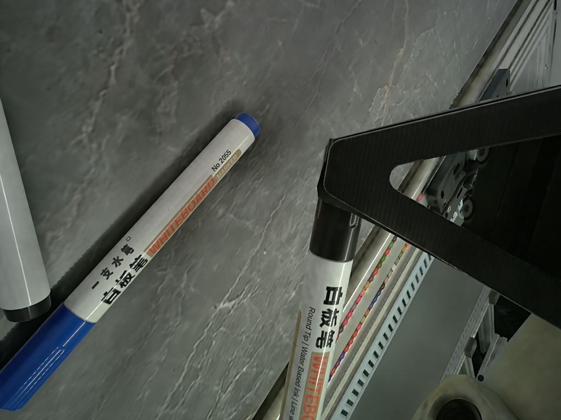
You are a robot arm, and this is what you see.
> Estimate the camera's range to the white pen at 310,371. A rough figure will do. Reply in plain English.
I'd say 0.10m.
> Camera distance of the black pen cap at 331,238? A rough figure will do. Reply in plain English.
0.10m or so.
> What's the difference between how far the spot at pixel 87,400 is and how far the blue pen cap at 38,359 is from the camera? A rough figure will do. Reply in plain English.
0.03m farther.
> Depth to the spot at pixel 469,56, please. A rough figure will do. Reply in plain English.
Its depth is about 0.33m.
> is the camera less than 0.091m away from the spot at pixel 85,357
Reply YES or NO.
NO.
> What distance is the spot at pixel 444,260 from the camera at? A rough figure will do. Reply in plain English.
Somewhere near 0.09m.
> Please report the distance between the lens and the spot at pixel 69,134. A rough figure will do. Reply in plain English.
The spot at pixel 69,134 sits about 0.11m away.
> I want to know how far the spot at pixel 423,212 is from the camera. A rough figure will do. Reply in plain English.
Looks like 0.09m.
